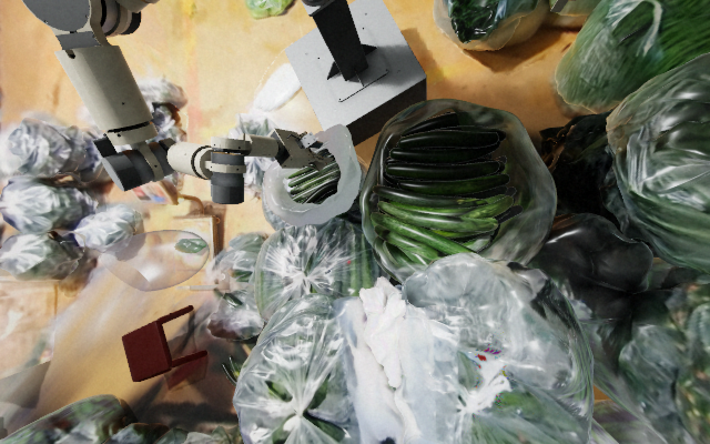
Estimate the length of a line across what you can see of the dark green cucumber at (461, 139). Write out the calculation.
True size ≈ 24.2 cm
Edges: (399, 139), (498, 139)
Size in pixels = 498 - 399 = 99 px
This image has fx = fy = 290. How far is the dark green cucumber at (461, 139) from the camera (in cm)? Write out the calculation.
Distance from the camera = focal length · true size / size in pixels = 290 · 24.2 / 99 = 70.9 cm
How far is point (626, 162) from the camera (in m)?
0.676
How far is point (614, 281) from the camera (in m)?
0.743
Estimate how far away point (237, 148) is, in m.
0.510
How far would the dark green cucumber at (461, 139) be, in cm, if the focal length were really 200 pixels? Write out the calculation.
Distance from the camera = focal length · true size / size in pixels = 200 · 24.2 / 99 = 48.9 cm
